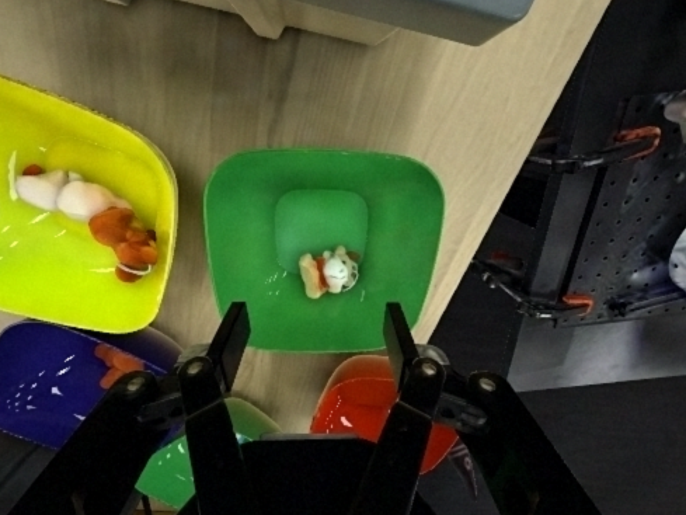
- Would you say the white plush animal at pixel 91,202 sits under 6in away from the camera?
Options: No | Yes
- No
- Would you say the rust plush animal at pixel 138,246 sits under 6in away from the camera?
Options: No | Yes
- No
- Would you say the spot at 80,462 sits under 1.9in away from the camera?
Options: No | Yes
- No
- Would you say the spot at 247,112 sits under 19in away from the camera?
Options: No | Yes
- Yes
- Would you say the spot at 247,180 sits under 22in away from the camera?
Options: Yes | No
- Yes
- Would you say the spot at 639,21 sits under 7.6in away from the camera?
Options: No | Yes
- No
